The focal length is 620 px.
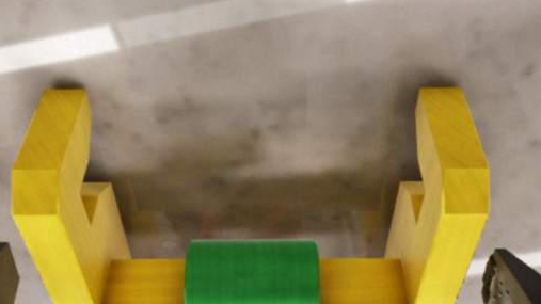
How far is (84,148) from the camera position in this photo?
0.088m

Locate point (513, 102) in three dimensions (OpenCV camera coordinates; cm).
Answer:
(3.6, -0.7, 9.1)

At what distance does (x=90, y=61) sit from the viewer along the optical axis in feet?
0.281

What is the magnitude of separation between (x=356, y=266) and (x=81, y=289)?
4.3 cm

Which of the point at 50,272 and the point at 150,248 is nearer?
the point at 50,272

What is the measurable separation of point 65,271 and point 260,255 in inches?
1.06

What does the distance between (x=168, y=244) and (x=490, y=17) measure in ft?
0.223

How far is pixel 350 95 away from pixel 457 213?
0.024m

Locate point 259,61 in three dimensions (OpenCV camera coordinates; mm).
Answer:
(-1, -13, 86)

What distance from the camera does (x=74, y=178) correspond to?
0.272 feet

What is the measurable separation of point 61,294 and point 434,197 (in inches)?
2.13

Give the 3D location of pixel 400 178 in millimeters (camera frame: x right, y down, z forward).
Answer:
(21, 4, 102)

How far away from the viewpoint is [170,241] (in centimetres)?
11.4

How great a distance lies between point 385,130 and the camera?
9.5 cm

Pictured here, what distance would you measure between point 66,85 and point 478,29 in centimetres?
5.7

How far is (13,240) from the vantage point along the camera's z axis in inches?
4.49

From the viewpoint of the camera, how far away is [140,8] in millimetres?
80

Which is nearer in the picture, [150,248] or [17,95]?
[17,95]

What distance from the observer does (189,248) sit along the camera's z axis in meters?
0.085

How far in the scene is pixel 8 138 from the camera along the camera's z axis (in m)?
0.096

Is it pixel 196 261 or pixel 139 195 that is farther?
pixel 139 195
